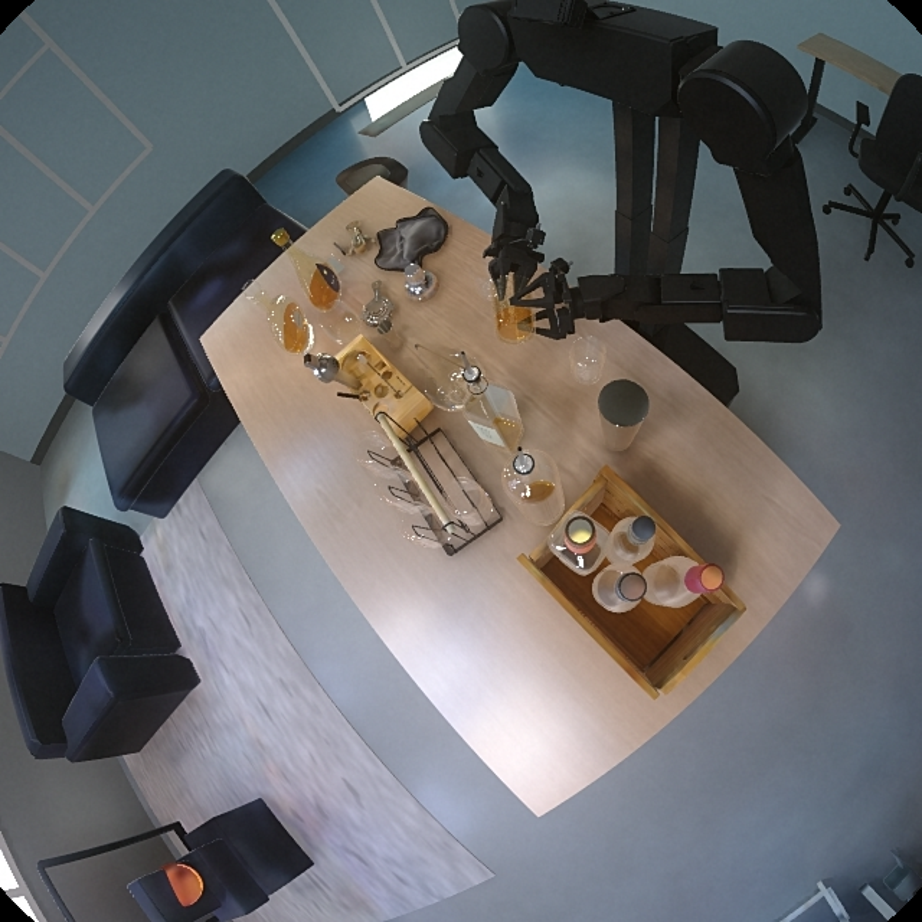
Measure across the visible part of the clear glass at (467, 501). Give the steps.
Real span ≈ 5.9 cm
Edge pixels: (453, 515), (481, 488)
Span in the image = √((481 − 453)² + (515 − 488)²) = 39 px
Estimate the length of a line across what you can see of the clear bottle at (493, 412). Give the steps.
Real span ≈ 8.8 cm
Edge pixels: (474, 428), (514, 397)
Span in the image = √((514 − 474)² + (428 − 397)²) = 51 px
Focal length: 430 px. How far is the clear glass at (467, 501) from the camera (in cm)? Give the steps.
Depth = focal length × real span ÷ span in the image = 430 × 5.9 ÷ 39 = 65.1 cm
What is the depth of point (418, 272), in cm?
94.7
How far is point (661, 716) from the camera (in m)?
0.613
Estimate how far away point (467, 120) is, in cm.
73.8
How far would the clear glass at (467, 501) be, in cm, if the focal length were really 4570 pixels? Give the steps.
Depth = focal length × real span ÷ span in the image = 4570 × 5.9 ÷ 39 = 691.4 cm
